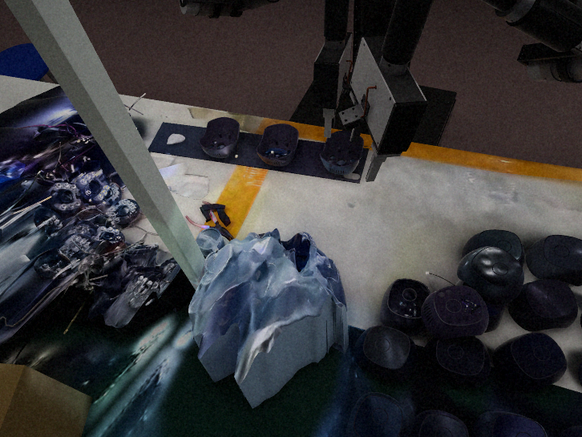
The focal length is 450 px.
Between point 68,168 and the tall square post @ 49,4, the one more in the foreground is the tall square post @ 49,4.
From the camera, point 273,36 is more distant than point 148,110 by 1373 mm.
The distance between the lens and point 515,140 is 1956 mm.
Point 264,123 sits 1109 mm from the camera.
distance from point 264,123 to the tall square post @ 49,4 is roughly 738 mm
